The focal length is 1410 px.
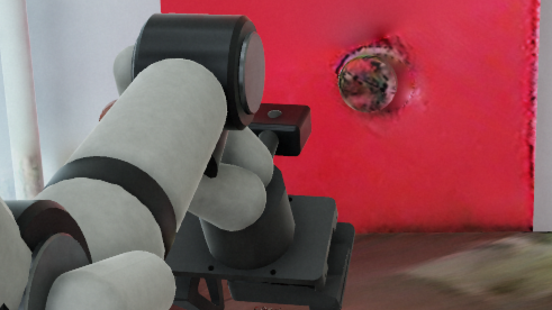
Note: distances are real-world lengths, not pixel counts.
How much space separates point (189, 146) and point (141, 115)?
1.09 inches

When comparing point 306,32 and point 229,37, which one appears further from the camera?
point 306,32

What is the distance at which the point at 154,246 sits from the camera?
62.1 cm

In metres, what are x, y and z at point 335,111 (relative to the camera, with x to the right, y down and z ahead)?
(0.049, -0.036, 1.162)

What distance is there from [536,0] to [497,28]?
3.8cm

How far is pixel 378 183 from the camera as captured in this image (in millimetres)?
1180

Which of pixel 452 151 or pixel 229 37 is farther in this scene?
pixel 452 151

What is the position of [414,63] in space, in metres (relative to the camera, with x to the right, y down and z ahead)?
(0.112, -0.074, 1.138)

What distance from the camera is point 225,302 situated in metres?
1.070

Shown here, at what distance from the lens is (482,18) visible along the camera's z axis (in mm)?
1117

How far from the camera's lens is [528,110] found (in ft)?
3.740

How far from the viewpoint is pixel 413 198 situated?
1181 millimetres

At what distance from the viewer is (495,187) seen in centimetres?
116.8

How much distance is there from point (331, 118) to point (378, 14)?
98mm

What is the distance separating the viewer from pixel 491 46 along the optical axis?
112.5 centimetres

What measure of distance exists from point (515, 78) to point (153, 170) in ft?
1.787

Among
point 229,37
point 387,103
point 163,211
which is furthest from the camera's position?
point 387,103

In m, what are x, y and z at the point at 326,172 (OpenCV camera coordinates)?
(0.042, 0.015, 1.183)

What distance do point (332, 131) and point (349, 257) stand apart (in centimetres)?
26.8

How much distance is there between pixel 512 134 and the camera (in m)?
1.149

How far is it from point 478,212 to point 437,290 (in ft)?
0.406

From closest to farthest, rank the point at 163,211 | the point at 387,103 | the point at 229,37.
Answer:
the point at 163,211 → the point at 229,37 → the point at 387,103
